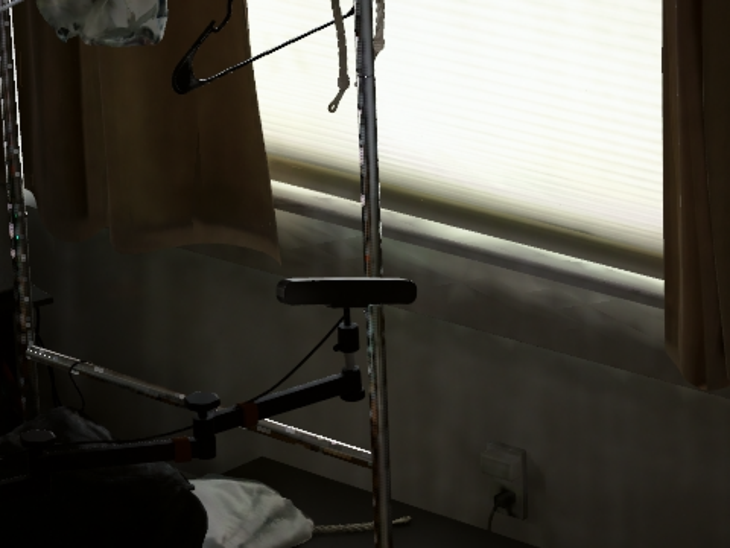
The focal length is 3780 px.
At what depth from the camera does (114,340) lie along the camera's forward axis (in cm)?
694.4

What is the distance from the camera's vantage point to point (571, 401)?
622.5 cm

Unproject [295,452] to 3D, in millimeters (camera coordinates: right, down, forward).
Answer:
(-123, 317, 6709)

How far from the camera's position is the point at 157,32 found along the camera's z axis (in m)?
5.28

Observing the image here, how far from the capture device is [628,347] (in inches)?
237.71

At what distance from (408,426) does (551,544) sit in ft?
1.11

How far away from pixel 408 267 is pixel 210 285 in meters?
0.54

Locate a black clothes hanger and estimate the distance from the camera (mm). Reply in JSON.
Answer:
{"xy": [189, 82], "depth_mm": 4955}

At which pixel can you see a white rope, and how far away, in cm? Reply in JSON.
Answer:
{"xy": [342, 84], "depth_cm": 494.8}

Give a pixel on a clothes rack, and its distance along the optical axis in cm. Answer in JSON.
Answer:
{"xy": [9, 133], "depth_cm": 547.4}

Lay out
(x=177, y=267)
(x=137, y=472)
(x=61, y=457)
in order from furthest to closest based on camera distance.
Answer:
1. (x=177, y=267)
2. (x=137, y=472)
3. (x=61, y=457)

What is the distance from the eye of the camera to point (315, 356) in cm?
660.0

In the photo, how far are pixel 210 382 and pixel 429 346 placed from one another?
1.838 ft

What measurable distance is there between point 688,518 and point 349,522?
22.60 inches

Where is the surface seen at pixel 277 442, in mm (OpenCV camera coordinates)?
(-156, 299, 6732)

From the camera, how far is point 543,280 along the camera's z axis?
611.7 centimetres

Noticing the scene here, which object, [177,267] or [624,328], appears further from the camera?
[177,267]

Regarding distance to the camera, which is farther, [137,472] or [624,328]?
[624,328]

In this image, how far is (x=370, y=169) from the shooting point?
5.00 metres

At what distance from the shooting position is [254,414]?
176.56 inches
